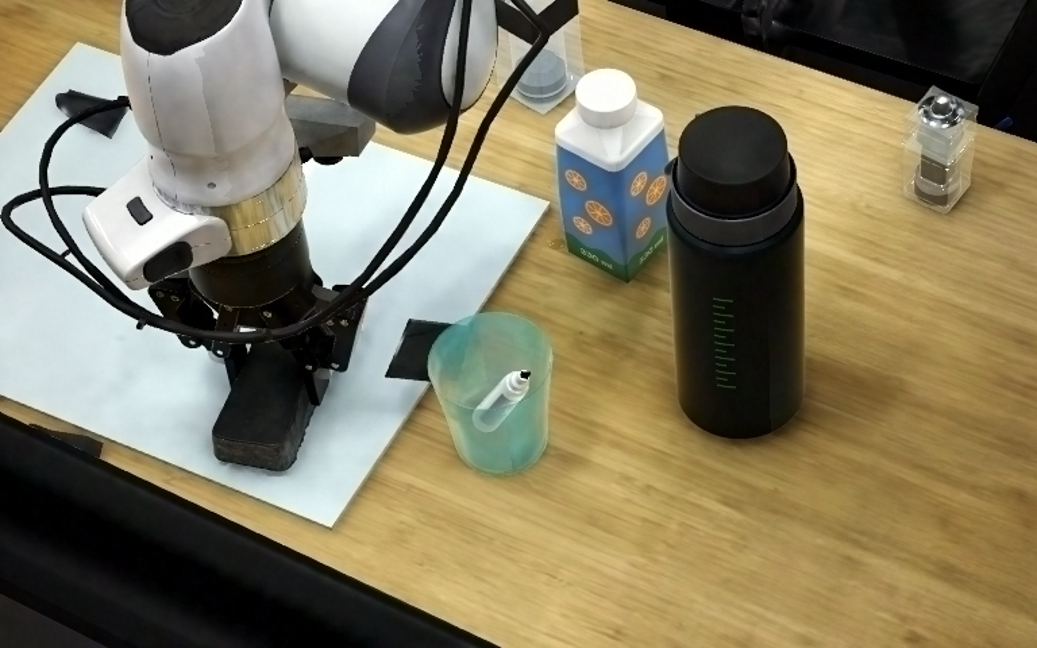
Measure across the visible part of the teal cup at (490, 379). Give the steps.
Physical span ~ 10.4 cm
Edge pixels: (490, 312), (490, 474)
Apparent span = 474 - 312 = 162 px
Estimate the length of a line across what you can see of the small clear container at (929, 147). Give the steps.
Physical span ~ 5.0 cm
Edge pixels: (902, 144), (973, 153)
Apparent span = sqrt((973 - 902)**2 + (153 - 144)**2) = 72 px
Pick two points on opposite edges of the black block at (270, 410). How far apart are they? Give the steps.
Physical span ~ 5.6 cm
Edge pixels: (229, 391), (307, 427)
Apparent span = sqrt((307 - 229)**2 + (427 - 391)**2) = 86 px
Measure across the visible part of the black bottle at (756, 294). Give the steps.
Physical span ~ 8.1 cm
Edge pixels: (671, 299), (804, 292)
Apparent span = sqrt((804 - 671)**2 + (299 - 292)**2) = 133 px
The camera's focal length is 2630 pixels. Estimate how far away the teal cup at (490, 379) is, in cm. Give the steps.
Distance = focal length * physical span / apparent span = 2630 * 10.4 / 162 = 168.8 cm
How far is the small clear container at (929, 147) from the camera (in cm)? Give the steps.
Distance = focal length * physical span / apparent span = 2630 * 5.0 / 72 = 182.6 cm
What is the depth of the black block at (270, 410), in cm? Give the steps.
Distance = focal length * physical span / apparent span = 2630 * 5.6 / 86 = 171.3 cm
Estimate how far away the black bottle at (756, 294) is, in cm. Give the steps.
Distance = focal length * physical span / apparent span = 2630 * 8.1 / 133 = 160.2 cm
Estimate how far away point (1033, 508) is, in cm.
162.3
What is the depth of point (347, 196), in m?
1.830
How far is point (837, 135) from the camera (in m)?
1.832
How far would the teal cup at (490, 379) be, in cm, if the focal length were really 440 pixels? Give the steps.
Distance = focal length * physical span / apparent span = 440 * 10.4 / 162 = 28.2 cm
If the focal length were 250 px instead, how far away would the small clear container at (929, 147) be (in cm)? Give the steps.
Distance = focal length * physical span / apparent span = 250 * 5.0 / 72 = 17.4 cm
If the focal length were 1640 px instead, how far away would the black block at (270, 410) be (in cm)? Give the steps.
Distance = focal length * physical span / apparent span = 1640 * 5.6 / 86 = 106.8 cm
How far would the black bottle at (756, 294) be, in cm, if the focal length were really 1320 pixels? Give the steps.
Distance = focal length * physical span / apparent span = 1320 * 8.1 / 133 = 80.4 cm
